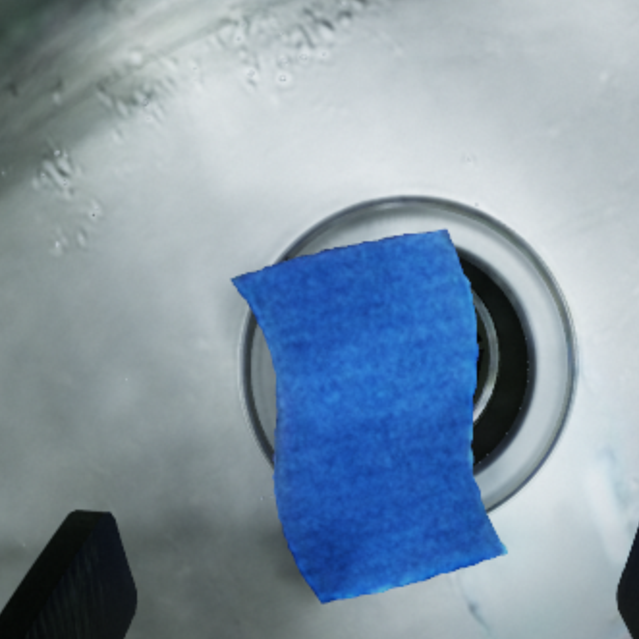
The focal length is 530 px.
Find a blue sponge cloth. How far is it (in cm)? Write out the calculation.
Location: (373, 369)
Endpoints: (343, 245), (411, 582)
Apparent size = sqrt((411 - 343)**2 + (582 - 245)**2) = 344 px
Physical size ~ 11.1 cm
Depth = focal length * physical size / apparent size = 530 * 11.1 / 344 = 17.1 cm
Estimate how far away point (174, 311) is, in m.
0.174
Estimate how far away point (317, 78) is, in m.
0.163
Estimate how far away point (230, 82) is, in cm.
16.0
